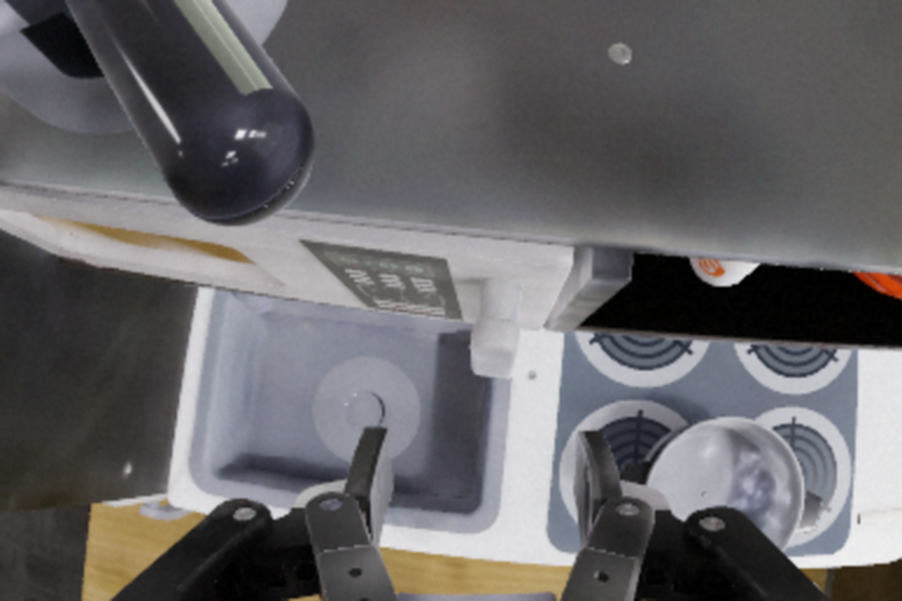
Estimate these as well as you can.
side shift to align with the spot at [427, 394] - left: 2 inches
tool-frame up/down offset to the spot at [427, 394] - down: 7 inches
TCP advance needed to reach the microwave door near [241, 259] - 5 inches
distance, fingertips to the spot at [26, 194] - 7 inches
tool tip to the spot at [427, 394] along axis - 16 inches
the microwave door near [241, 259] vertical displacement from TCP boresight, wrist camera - up: 1 inch
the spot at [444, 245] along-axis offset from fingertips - 1 inch
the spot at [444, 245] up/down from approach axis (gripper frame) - up: 2 inches
